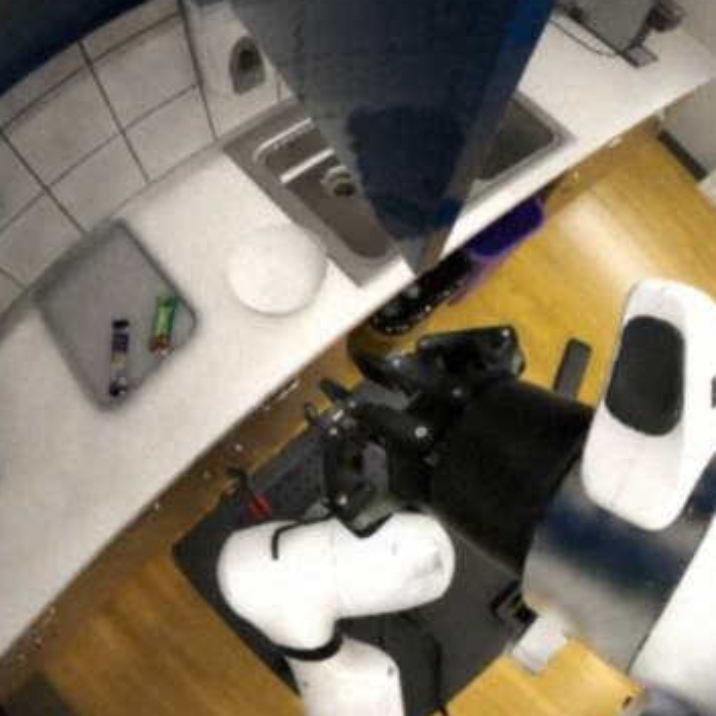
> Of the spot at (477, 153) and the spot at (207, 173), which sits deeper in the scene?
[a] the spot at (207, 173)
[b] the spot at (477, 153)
[a]
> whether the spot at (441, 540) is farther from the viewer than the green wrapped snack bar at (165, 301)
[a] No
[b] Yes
[a]
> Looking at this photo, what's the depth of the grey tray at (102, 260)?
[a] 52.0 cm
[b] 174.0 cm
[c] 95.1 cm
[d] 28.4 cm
[c]
